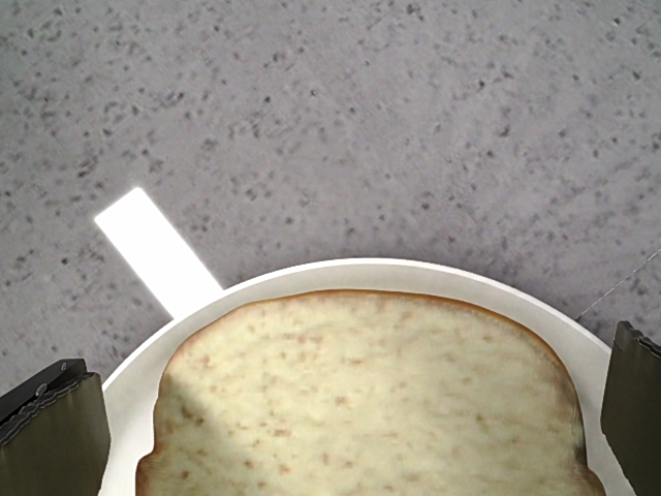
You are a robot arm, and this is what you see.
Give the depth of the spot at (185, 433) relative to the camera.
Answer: The camera is 5.5 in from the spot at (185, 433).
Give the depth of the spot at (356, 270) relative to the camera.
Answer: The camera is 6.3 in from the spot at (356, 270).
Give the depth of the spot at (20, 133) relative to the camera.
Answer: The camera is 7.6 in from the spot at (20, 133).
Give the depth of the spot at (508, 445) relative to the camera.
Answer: The camera is 5.2 in from the spot at (508, 445).
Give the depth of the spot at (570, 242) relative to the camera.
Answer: The camera is 7.0 in from the spot at (570, 242).
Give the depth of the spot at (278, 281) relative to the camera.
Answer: The camera is 6.3 in from the spot at (278, 281).
